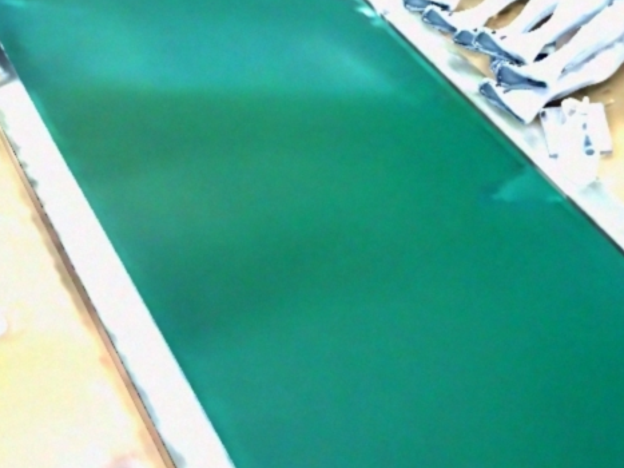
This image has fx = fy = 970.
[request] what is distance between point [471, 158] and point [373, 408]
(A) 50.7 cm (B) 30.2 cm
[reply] B
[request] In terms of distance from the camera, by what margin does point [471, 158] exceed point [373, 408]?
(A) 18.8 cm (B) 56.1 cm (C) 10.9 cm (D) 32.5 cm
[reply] A
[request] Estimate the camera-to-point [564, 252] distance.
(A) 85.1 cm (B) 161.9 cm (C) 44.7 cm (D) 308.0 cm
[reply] A
